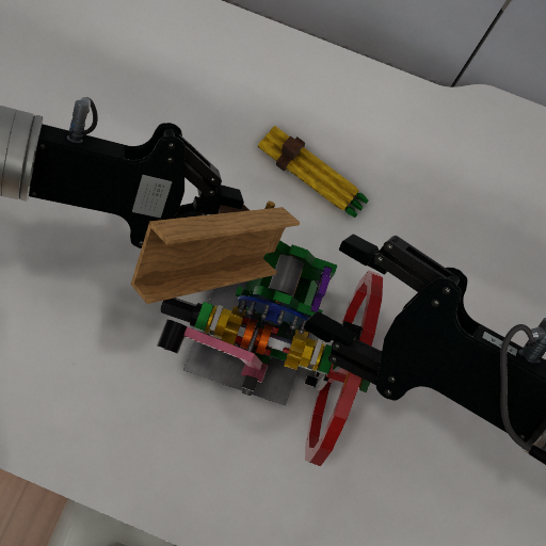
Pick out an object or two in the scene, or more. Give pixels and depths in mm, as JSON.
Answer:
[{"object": "blue pegged disc", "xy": [271, 309], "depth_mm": 507}, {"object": "roller", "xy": [289, 266], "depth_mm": 484}, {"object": "trough", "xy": [182, 263], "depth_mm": 367}, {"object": "flywheel", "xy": [333, 430], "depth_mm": 434}, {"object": "sheaf", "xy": [294, 150], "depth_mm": 624}]

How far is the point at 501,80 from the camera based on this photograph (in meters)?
0.673

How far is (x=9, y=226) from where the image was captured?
2.062ft

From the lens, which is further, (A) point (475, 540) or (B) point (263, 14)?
(B) point (263, 14)

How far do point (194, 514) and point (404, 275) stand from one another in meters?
0.370

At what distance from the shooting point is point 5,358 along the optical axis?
23.60 inches

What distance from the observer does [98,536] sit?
0.956 m

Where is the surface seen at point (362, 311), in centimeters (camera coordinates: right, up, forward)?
(9.7, -4.2, 62.4)

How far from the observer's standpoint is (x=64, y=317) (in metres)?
0.611

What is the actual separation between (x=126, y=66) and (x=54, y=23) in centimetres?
10.2

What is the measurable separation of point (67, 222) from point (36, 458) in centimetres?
24.8

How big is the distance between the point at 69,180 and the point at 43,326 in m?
0.279

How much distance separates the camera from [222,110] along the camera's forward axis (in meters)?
0.666

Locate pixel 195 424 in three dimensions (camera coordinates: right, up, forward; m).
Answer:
(-0.080, -0.157, 0.593)

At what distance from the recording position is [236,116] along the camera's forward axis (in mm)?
665

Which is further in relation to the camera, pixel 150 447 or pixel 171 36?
pixel 171 36

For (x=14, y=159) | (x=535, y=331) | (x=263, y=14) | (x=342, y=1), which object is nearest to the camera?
(x=535, y=331)

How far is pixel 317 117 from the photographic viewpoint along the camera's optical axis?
2.195ft
